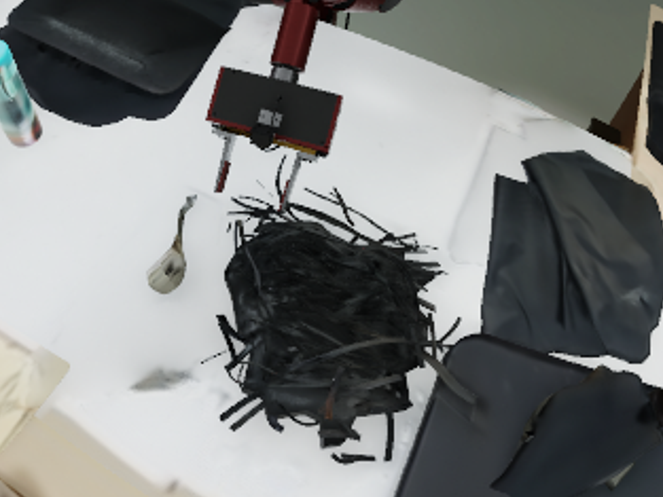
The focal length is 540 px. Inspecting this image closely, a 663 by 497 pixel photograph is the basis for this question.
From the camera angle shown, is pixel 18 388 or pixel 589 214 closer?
pixel 18 388

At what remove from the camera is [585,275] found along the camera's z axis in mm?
854

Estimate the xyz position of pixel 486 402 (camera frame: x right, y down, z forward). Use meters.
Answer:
(0.217, 0.212, 0.714)

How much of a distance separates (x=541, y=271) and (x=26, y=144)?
0.909 metres

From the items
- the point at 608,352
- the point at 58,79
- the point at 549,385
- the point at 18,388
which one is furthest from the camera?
the point at 58,79

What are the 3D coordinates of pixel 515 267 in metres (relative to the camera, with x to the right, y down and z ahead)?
(0.304, 0.037, 0.865)

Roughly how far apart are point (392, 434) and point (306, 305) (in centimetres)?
20.9

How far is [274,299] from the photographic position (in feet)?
2.399

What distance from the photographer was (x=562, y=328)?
80.9 cm

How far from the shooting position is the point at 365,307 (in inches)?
29.11

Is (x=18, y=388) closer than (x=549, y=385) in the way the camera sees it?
Yes

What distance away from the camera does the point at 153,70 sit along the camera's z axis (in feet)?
3.126

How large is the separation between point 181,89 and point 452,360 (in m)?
0.677

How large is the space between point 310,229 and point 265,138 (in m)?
0.196

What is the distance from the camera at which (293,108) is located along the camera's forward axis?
64.8 cm

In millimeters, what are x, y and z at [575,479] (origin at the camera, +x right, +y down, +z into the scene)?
(338, 310, 647)

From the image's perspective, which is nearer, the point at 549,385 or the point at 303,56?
the point at 303,56

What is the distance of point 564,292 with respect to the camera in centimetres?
84.2

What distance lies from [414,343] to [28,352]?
527mm

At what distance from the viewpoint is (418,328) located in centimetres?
77.1

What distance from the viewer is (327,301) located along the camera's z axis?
0.732m

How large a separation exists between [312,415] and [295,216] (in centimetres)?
31.7

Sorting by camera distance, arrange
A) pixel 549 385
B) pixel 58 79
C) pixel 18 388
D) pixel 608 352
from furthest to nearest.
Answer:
pixel 58 79, pixel 608 352, pixel 549 385, pixel 18 388
